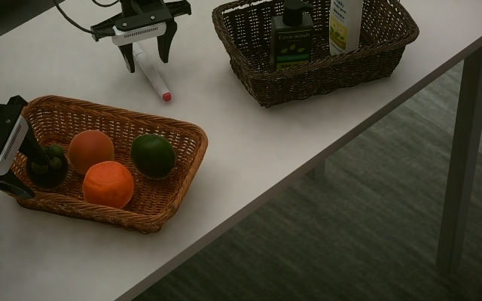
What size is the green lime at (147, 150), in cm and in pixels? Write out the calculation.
Physical size ~ 7.3 cm
Endpoints: (135, 138), (170, 173)
Size in the image = sqrt((170 - 135)**2 + (173 - 138)**2) = 49 px
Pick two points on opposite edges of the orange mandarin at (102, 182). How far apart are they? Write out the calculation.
Physical size ~ 7.1 cm
Endpoints: (84, 179), (133, 188)
Size in the image = sqrt((133 - 84)**2 + (188 - 179)**2) = 50 px
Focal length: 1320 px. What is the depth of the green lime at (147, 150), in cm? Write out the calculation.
Distance = focal length * physical size / size in the image = 1320 * 7.3 / 49 = 196.7 cm
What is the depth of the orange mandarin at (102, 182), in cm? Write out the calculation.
Distance = focal length * physical size / size in the image = 1320 * 7.1 / 50 = 187.4 cm
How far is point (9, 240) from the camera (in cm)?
190.1
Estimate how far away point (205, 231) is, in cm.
191.1
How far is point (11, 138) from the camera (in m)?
1.715
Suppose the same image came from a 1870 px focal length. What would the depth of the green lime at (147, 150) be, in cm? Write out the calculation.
Distance = focal length * physical size / size in the image = 1870 * 7.3 / 49 = 278.6 cm
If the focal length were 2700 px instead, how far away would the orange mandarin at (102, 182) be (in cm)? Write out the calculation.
Distance = focal length * physical size / size in the image = 2700 * 7.1 / 50 = 383.4 cm
